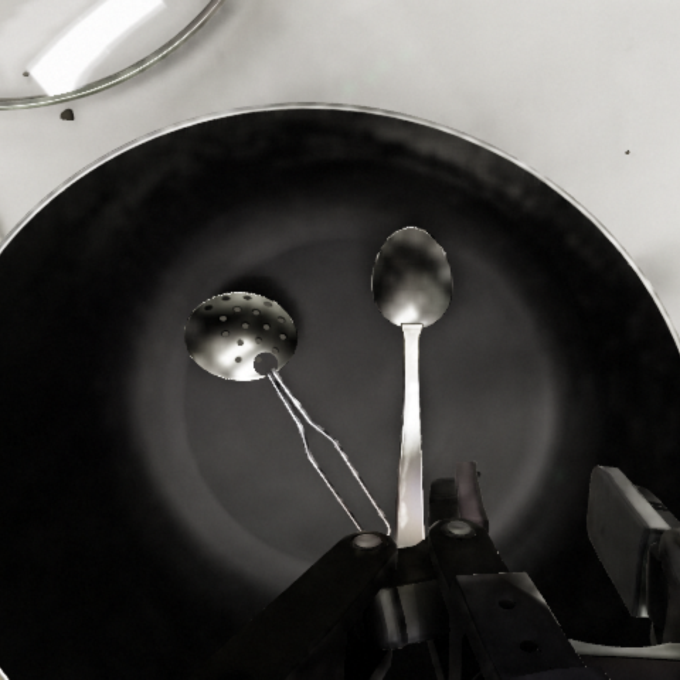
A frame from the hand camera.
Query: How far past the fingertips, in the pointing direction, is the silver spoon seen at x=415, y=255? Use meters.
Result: About 0.098 meters.
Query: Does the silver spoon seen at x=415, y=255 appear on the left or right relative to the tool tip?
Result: Left.
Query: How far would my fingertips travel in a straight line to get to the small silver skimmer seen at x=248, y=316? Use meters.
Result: About 0.159 meters.
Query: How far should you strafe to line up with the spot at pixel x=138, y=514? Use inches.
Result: Left 6.6 inches.
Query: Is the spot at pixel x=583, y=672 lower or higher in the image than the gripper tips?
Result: Lower.
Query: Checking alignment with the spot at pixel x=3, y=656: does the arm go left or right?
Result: Left.
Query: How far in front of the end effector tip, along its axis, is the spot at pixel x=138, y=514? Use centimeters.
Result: About 9.8 centimeters.
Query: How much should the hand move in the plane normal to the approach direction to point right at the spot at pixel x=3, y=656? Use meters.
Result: Left 0.171 meters, down 0.064 meters.
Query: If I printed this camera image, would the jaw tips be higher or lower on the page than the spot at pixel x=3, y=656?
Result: Higher.
